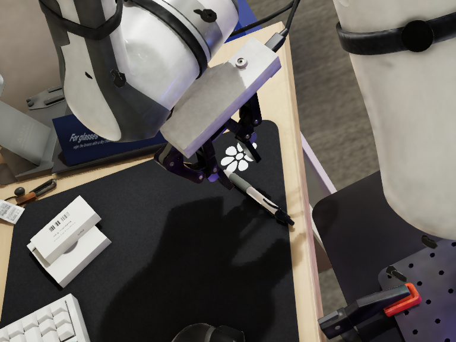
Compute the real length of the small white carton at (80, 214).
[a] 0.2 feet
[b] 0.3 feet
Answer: [b]
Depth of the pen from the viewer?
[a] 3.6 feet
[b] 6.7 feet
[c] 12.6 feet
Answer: [a]
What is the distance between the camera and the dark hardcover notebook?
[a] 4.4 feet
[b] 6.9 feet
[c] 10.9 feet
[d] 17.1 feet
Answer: [a]
